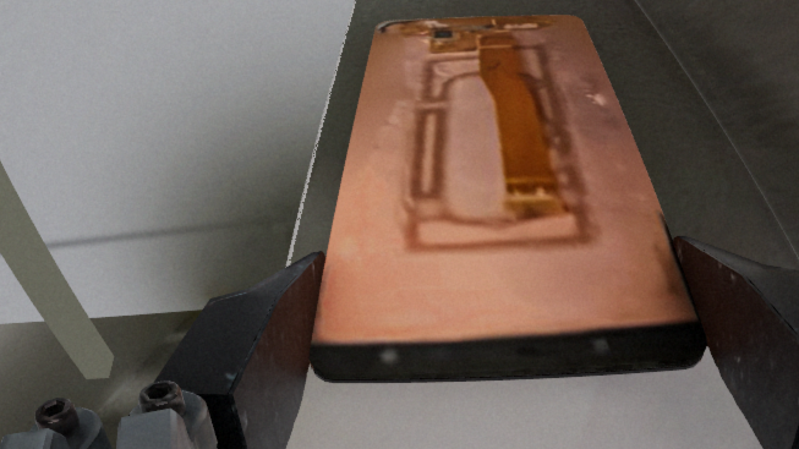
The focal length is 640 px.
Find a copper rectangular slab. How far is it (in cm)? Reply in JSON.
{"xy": [483, 280], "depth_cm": 12.4}
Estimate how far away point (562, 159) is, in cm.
15.2
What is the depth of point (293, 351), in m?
0.102
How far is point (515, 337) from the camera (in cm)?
11.4
